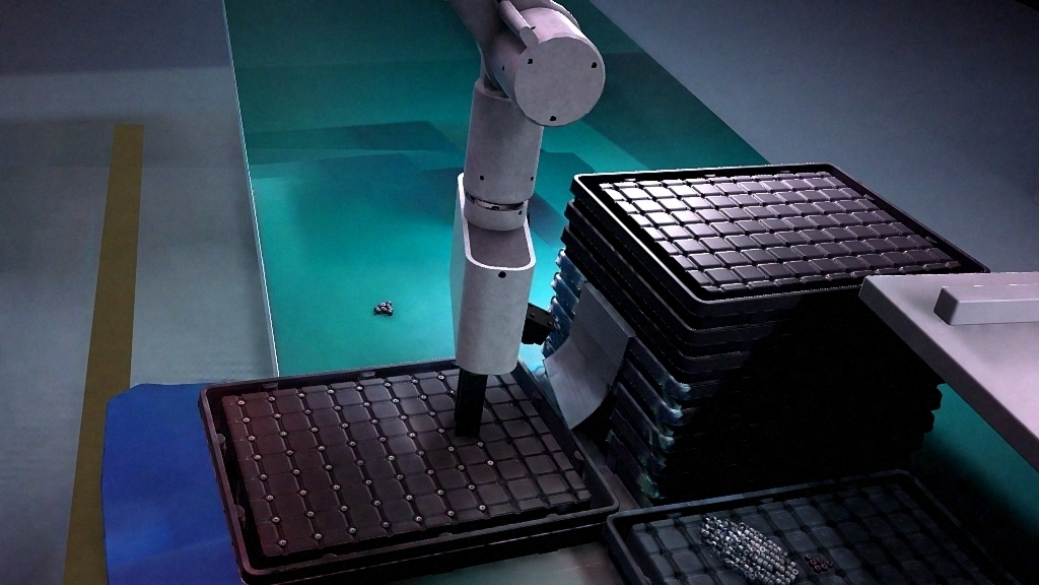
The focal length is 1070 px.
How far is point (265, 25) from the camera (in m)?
1.829
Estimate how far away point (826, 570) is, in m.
0.783
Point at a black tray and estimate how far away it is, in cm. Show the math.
Position in the image: (521, 427)
Endpoints: (219, 493), (586, 451)
Size in pixels = √((586 - 219)² + (493 - 451)²) = 369 px
Actual size ≈ 28.9 cm
Distance = focal length · actual size / size in pixels = 1070 · 28.9 / 369 = 83.8 cm
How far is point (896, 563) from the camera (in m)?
0.808
